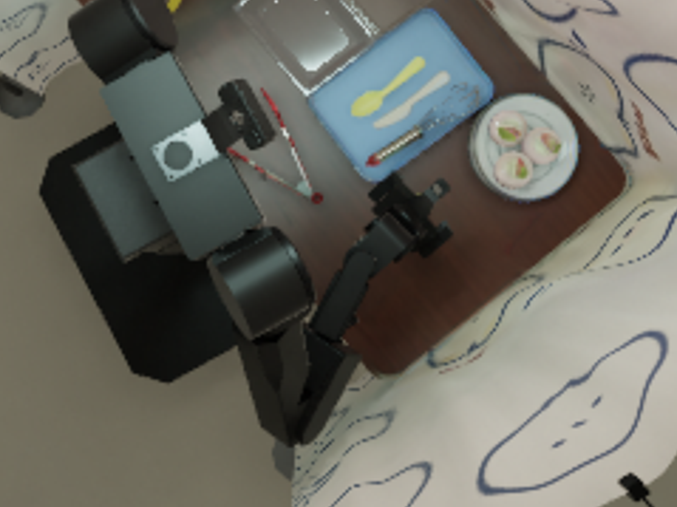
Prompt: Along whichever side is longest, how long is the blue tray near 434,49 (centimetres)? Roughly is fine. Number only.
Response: 30

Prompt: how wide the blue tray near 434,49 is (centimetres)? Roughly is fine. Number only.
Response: 21

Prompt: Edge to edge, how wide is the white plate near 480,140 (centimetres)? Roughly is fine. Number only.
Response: 20

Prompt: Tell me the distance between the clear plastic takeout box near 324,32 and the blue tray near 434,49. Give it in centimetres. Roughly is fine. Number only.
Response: 21

